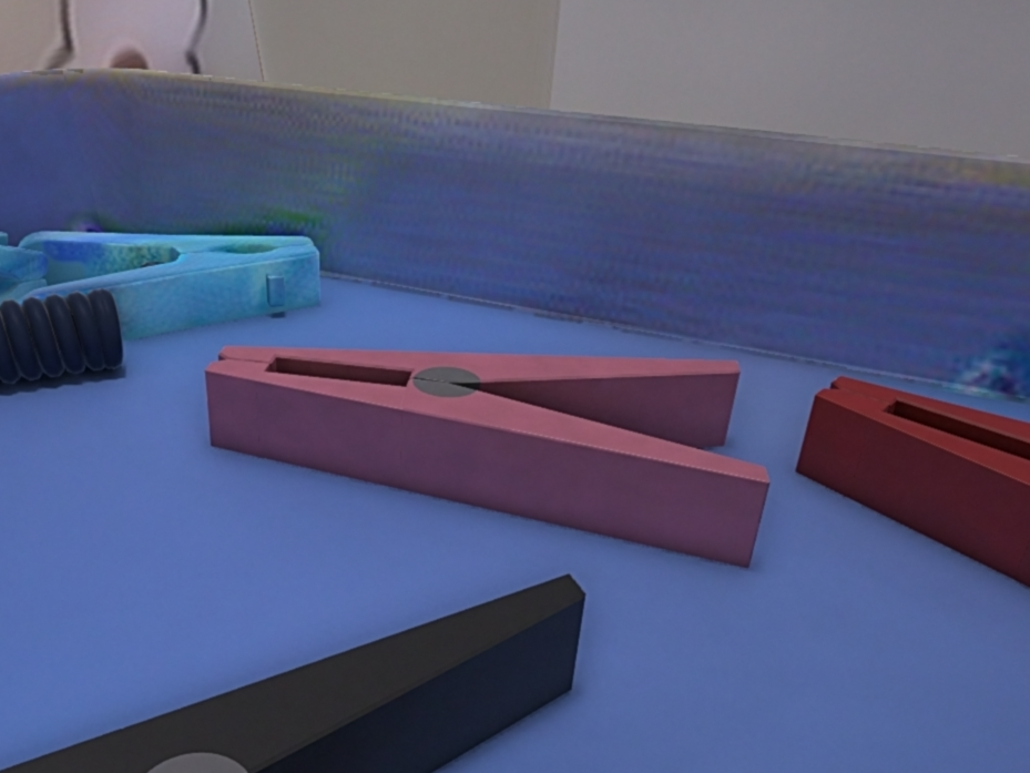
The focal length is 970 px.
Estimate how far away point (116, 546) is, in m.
0.11
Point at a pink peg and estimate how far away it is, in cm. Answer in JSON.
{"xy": [294, 405], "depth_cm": 12.6}
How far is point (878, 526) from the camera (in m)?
0.12
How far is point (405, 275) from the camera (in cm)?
18.7
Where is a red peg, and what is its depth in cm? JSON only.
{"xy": [856, 434], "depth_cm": 12.1}
